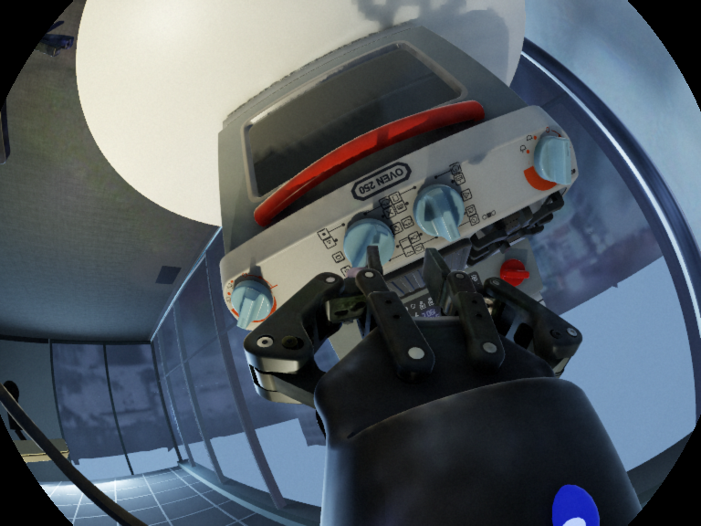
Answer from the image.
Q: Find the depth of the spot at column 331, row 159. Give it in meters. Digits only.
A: 0.219
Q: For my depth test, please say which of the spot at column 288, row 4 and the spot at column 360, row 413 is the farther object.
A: spot at column 288, row 4
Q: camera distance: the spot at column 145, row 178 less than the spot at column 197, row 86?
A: no
